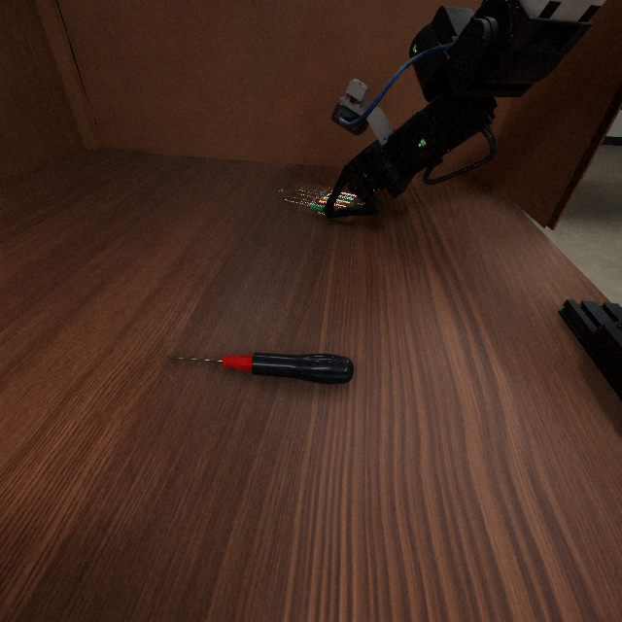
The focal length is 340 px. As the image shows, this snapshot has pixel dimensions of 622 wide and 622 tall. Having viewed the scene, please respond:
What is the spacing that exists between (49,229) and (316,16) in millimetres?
488

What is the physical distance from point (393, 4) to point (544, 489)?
632 mm

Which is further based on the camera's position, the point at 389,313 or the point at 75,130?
the point at 75,130

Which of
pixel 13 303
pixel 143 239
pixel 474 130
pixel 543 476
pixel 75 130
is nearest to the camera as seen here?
pixel 543 476

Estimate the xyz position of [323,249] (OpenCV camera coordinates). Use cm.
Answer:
(1.5, -7.5, 41.2)

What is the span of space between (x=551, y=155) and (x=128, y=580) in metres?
0.625

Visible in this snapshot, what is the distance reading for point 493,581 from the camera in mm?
169

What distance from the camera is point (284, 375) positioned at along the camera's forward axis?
0.251m

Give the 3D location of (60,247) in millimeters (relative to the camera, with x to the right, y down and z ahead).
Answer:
(-287, -73, 390)

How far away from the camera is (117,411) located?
9.16 inches

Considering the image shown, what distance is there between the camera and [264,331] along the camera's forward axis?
29.8 centimetres

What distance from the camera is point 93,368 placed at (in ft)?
0.852

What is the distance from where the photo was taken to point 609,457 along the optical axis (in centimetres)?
22.2

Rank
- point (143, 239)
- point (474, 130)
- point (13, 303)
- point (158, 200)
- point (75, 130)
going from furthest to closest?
point (75, 130)
point (158, 200)
point (143, 239)
point (474, 130)
point (13, 303)

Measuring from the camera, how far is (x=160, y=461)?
208 mm

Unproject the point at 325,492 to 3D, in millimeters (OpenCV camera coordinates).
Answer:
(8, 105, 198)

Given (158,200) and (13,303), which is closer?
(13,303)

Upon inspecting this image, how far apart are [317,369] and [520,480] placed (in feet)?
0.467

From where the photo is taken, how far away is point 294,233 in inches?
17.30

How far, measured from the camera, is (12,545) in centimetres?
17.2

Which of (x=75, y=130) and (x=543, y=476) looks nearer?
(x=543, y=476)

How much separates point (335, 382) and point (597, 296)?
31.3 centimetres

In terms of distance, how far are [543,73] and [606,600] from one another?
1.262 feet
